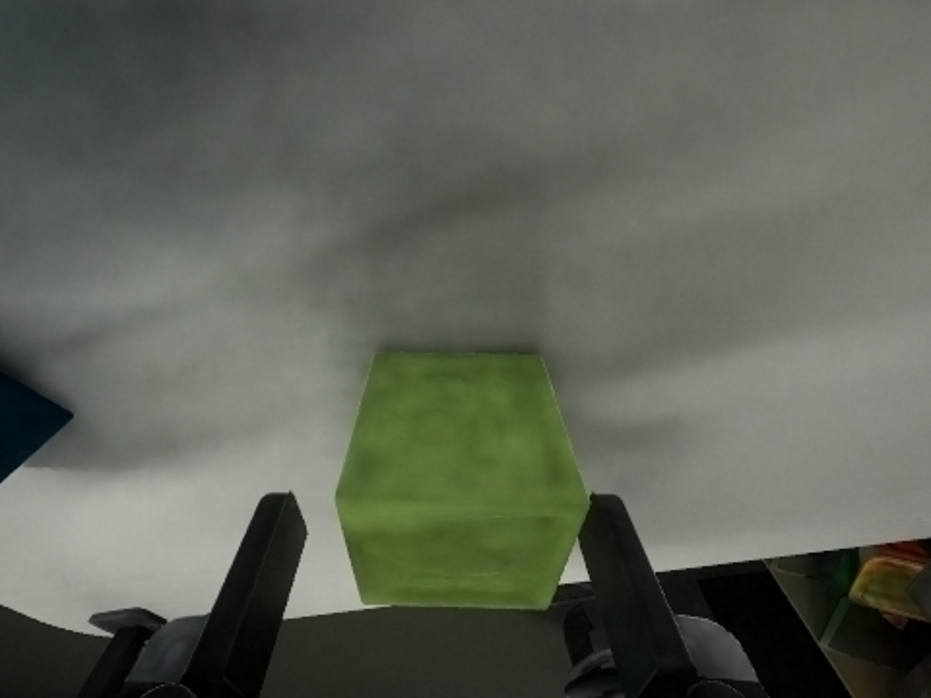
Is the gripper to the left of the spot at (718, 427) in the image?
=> yes
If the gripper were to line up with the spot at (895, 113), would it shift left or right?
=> right
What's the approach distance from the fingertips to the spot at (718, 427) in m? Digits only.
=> 0.029
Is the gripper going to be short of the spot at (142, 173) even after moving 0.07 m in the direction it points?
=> no
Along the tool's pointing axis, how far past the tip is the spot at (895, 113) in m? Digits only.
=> 0.030
